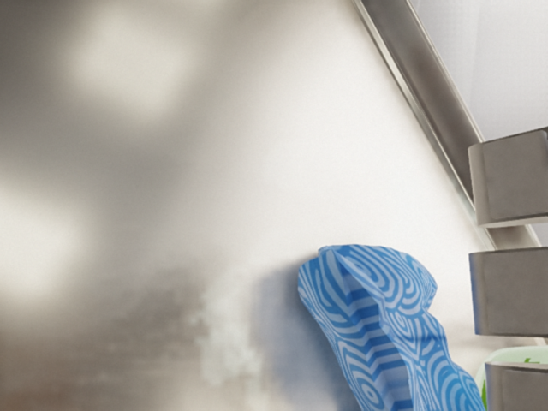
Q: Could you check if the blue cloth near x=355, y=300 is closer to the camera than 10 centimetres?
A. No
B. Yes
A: A
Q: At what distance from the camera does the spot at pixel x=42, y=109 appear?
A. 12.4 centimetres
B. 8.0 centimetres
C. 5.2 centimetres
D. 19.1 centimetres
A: D
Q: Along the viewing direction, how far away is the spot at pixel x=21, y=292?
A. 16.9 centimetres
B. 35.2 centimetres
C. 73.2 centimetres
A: A
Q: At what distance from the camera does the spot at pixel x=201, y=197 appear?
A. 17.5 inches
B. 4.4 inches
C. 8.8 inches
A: C
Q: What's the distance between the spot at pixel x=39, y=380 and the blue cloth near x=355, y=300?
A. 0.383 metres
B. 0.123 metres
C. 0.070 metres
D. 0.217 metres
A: B
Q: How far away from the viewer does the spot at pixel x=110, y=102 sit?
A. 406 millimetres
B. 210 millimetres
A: B
